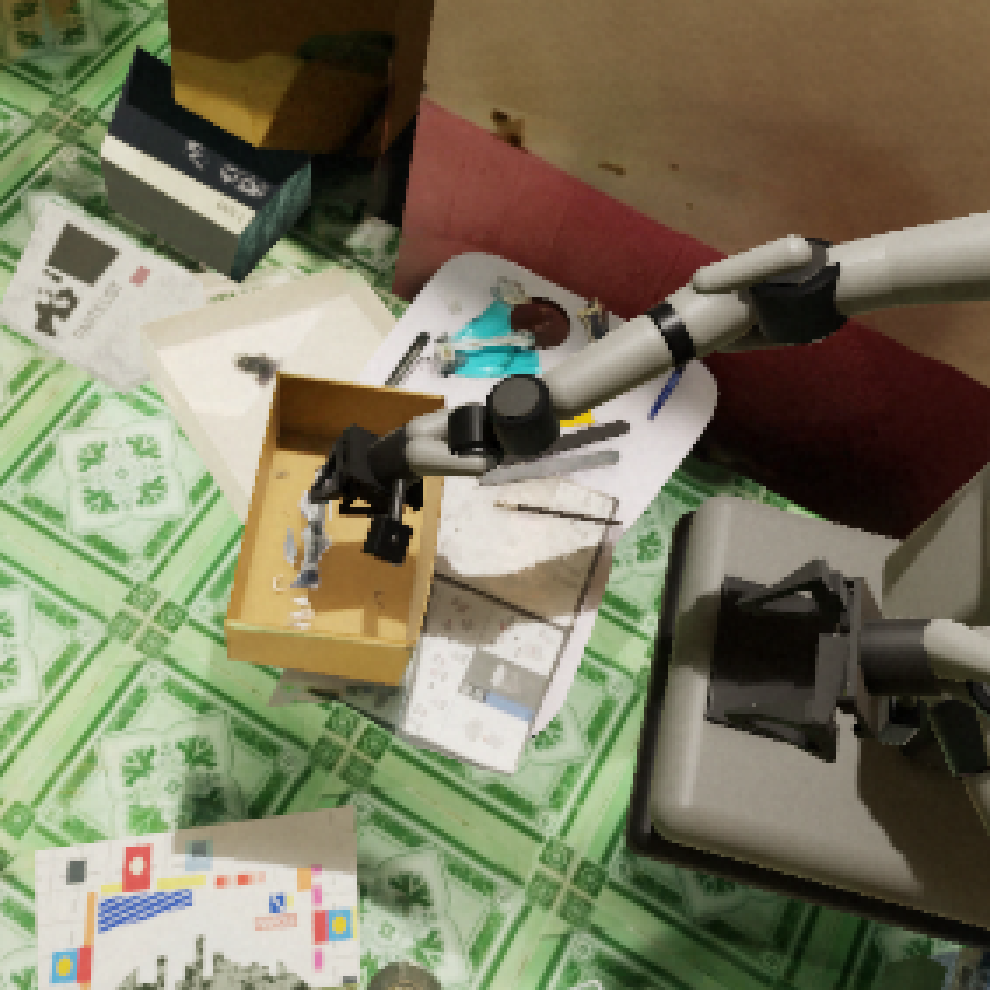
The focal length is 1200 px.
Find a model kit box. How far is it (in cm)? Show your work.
Location: (225, 208)
Opposite edges: (112, 119), (287, 230)
Span in pixels = √((287 - 112)² + (230 - 119)²) = 207 px
Physical span ≈ 31.1 cm
Distance from the camera = focal length × physical span / span in pixels = 1200 × 31.1 / 207 = 180.3 cm
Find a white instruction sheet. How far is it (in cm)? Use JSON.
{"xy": [495, 585], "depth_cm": 137.2}
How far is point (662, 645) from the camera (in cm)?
159.2
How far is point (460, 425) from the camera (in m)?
1.178
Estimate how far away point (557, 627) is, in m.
1.355
